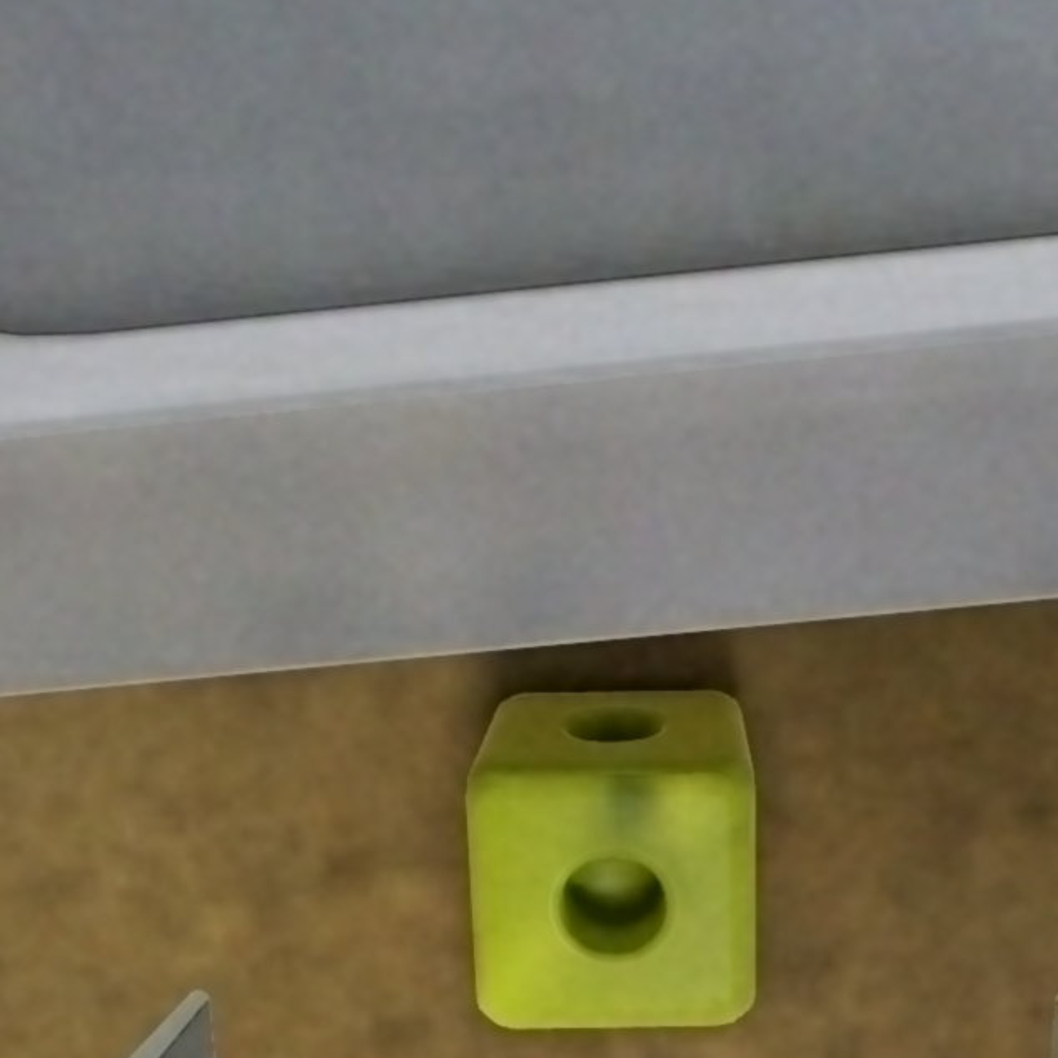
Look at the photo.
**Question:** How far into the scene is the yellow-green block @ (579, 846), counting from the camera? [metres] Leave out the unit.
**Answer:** 0.144

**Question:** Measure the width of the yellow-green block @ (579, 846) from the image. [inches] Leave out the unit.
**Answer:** 1.3

